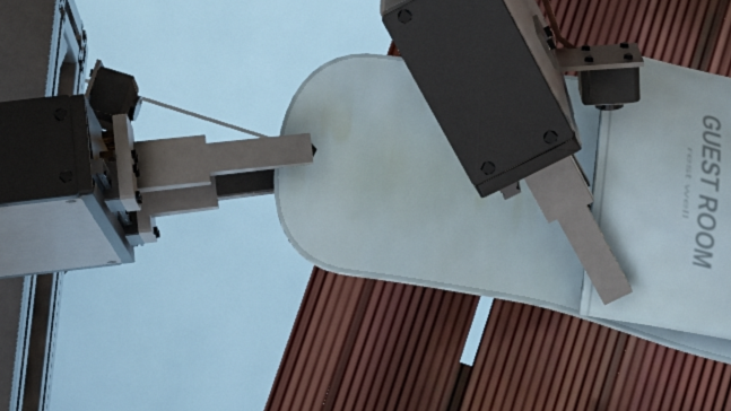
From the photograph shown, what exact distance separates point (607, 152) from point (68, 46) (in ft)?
1.645

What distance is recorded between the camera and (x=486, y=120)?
0.778 metres

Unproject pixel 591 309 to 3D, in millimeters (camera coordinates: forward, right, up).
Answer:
(889, 98, -45)

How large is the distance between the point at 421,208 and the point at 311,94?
0.239ft

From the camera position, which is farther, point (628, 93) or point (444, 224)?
point (444, 224)

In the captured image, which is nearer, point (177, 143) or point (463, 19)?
point (463, 19)

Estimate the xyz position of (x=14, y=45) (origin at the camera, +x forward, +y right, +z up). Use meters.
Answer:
(1.203, -0.207, 0.094)

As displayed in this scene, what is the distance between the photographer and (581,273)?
91.3 cm

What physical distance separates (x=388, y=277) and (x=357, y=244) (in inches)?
0.79

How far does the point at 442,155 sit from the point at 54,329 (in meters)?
0.439

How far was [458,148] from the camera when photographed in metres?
0.783

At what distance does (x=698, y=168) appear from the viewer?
0.886 m

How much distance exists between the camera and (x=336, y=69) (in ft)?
3.056

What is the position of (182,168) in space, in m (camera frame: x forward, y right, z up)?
(0.895, -0.080, 0.016)

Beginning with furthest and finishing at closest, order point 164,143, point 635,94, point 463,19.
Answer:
point 164,143 → point 635,94 → point 463,19

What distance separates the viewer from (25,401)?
4.082 ft

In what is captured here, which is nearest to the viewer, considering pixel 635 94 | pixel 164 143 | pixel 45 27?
pixel 635 94

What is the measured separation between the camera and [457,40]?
0.767 metres

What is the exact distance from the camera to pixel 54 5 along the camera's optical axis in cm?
121.0

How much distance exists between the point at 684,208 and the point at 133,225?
0.252 m

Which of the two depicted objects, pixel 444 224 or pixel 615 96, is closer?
pixel 615 96

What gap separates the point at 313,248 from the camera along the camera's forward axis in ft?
2.998

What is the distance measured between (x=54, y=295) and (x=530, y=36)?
56.2 cm
